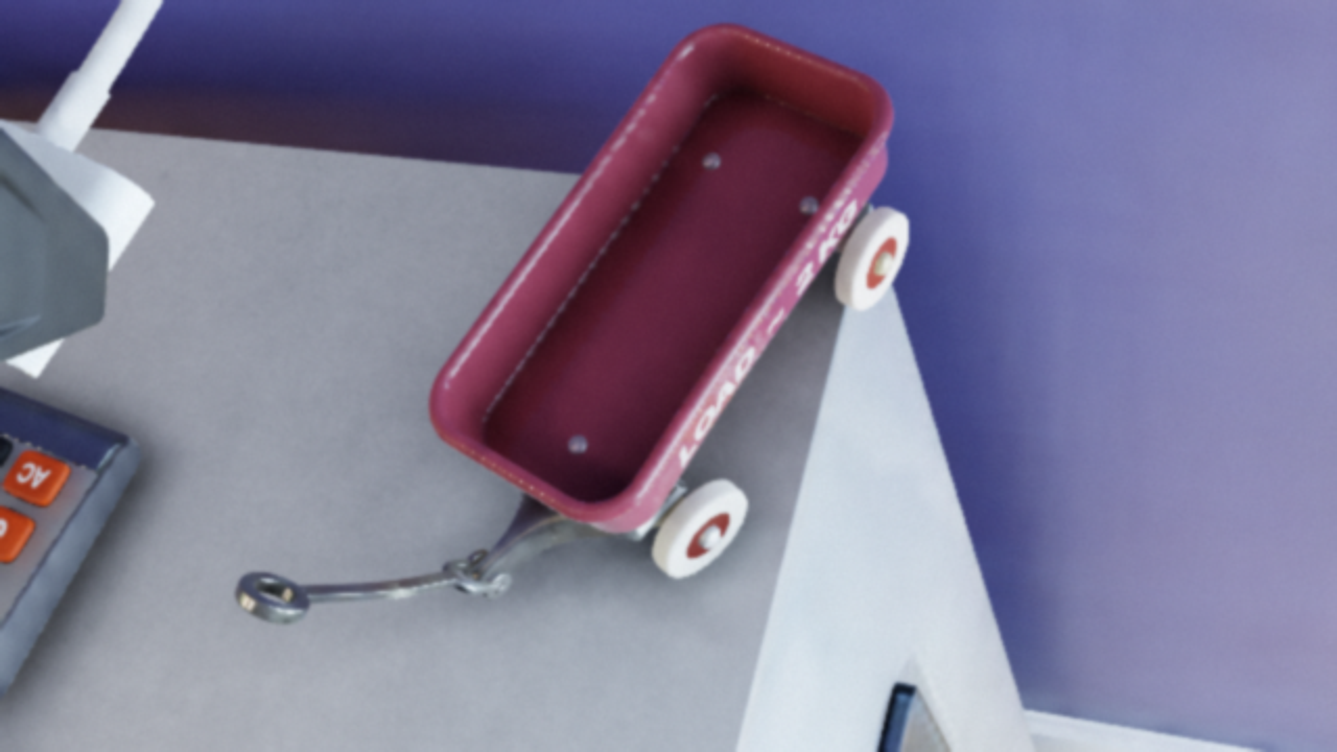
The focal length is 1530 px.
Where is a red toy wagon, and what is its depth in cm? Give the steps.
Position in the image: (771, 199)
Edges: (460, 590), (877, 80)
Size in the image = sqrt((877 - 460)**2 + (590 - 80)**2) = 659 px
Real size ~ 12.3 cm
Depth = focal length * real size / size in the image = 1530 * 12.3 / 659 = 28.6 cm
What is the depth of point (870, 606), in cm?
37.9
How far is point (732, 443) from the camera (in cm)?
30.8
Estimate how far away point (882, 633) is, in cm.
39.8
